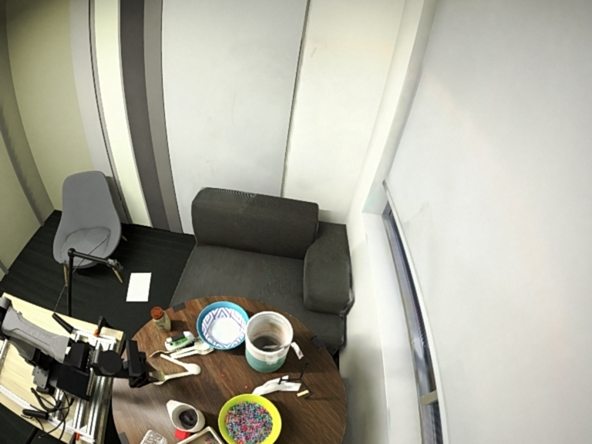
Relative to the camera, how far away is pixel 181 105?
163.4 cm

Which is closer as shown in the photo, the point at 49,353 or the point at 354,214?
the point at 49,353

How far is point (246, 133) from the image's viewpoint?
177.4 cm

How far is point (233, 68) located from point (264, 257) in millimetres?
1359

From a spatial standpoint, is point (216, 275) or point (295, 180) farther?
point (295, 180)

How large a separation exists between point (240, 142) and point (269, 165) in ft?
0.915

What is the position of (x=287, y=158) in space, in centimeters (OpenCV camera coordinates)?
(-5.9, -46.7, 189.0)

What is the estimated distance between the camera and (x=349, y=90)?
152.4 centimetres

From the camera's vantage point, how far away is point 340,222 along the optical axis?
2267 mm

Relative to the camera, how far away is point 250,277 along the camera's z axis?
5.843 feet

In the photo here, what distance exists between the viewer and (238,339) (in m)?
0.767

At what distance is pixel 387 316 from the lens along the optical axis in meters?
1.177

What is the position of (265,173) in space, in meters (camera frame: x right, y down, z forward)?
(-0.234, -0.370, 1.989)

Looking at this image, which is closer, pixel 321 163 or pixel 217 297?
pixel 217 297

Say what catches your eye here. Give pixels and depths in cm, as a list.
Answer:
- patterned bowl (213,334): 78.6 cm
- scrub brush (173,345): 73.1 cm
- yellow bowl (274,422): 59.9 cm

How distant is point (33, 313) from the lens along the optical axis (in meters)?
0.843

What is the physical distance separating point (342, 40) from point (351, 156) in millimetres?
831

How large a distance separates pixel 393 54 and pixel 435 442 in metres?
2.028
